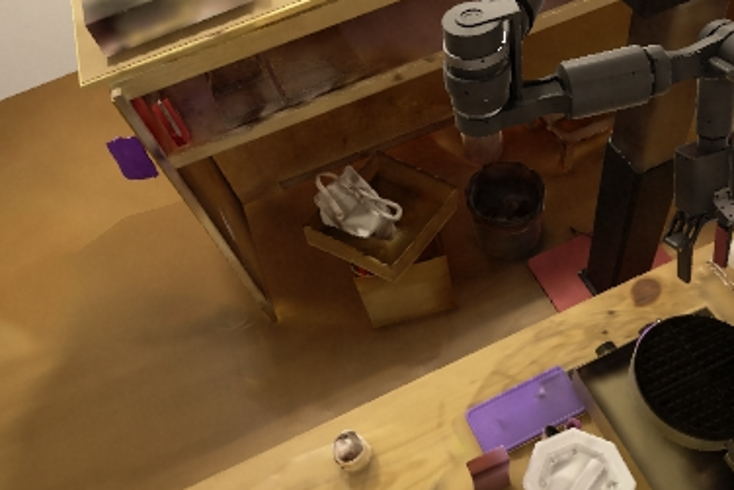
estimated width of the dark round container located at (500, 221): 0.3 meters
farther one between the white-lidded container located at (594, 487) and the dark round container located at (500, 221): the dark round container
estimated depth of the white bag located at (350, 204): 1.8 meters
